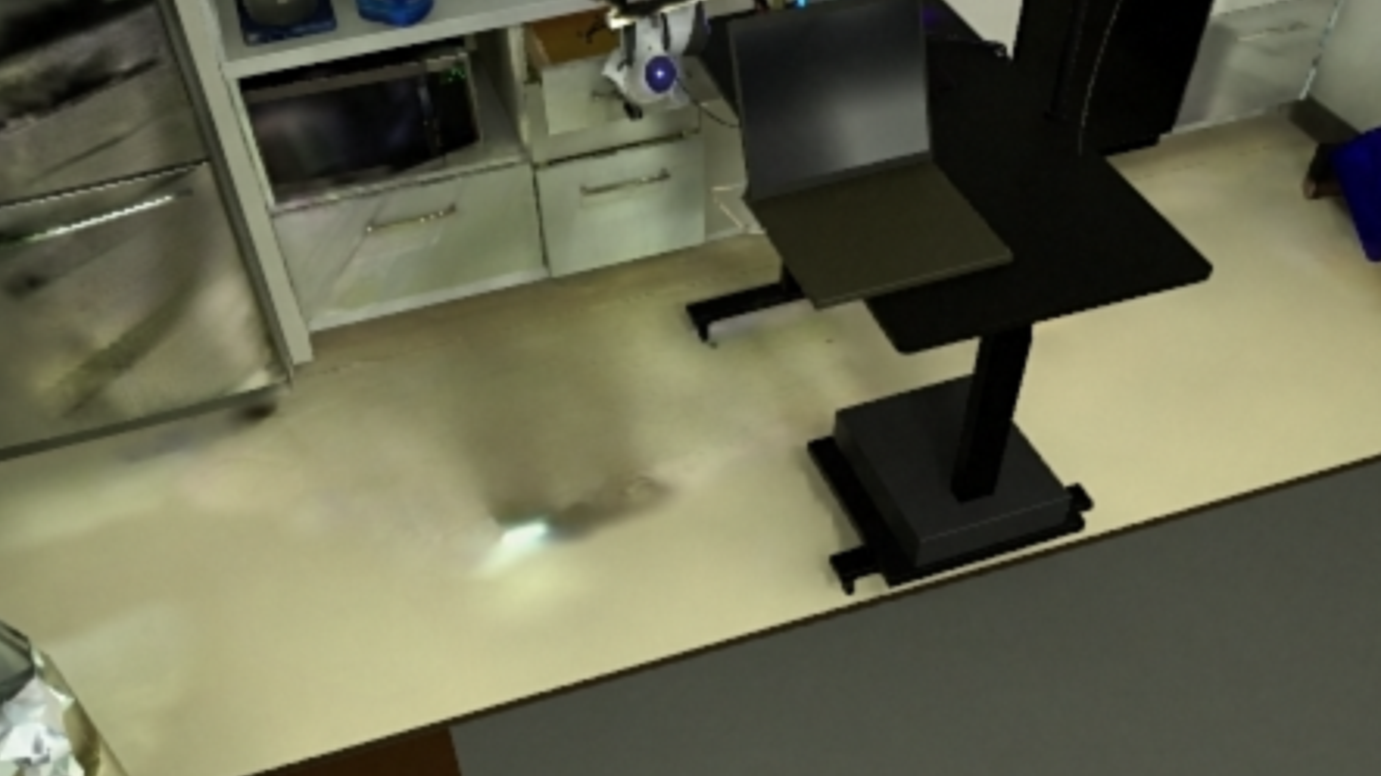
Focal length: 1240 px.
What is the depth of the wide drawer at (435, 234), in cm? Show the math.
Actual span ≈ 66.6 cm
Edge pixels: (286, 267), (536, 213)
Span in pixels = √((536 - 286)² + (267 - 213)²) = 256 px
Depth = focal length × actual span / span in pixels = 1240 × 66.6 / 256 = 322.6 cm
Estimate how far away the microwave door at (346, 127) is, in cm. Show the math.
Actual span ≈ 44.3 cm
Edge pixels: (255, 144), (436, 112)
Span in pixels = √((436 - 255)² + (144 - 112)²) = 184 px
Depth = focal length × actual span / span in pixels = 1240 × 44.3 / 184 = 298.5 cm
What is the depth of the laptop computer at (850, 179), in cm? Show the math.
Actual span ≈ 55.1 cm
Edge pixels: (806, 3), (879, 295)
Span in pixels = √((879 - 806)² + (295 - 3)²) = 301 px
Depth = focal length × actual span / span in pixels = 1240 × 55.1 / 301 = 227.0 cm
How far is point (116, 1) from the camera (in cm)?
239.5
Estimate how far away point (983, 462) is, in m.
2.570
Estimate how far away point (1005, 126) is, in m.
2.476
